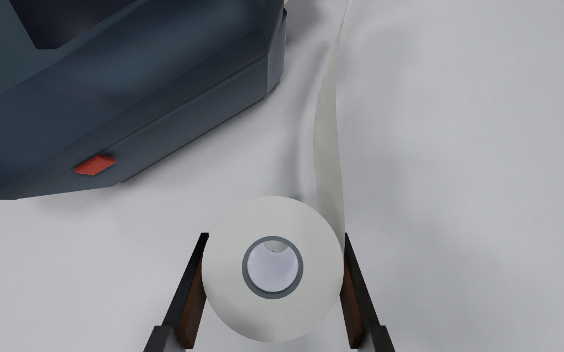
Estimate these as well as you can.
Q: Find the depth of the large white label roll seen at x=276, y=297. Reply in plain English.
A: Seen from the camera, the large white label roll seen at x=276, y=297 lies at a depth of 10.5 centimeters.
Q: Measure how much further back pixel x=461, y=329 is relative to pixel x=114, y=116. Reply in plain English.
A: The range offset of pixel x=461, y=329 beyond pixel x=114, y=116 is 9.6 centimeters.
Q: From the camera's point of view, is pixel x=362, y=174 or pixel x=56, y=128 farther away? Reply in plain English.
A: From the camera's viewpoint, the farther of pixel x=56, y=128 and pixel x=362, y=174 is pixel x=362, y=174.
Q: Could you figure out which of pixel x=36, y=17 and pixel x=291, y=146 is farther away? Reply in plain English.
A: Depth comparison of pixel x=36, y=17 and pixel x=291, y=146: the farther is pixel x=291, y=146.
Q: How far is pixel x=524, y=191 from me, looking through this camera? Reply in plain English.
A: The z-distance from the camera to pixel x=524, y=191 is 24.2 centimeters.
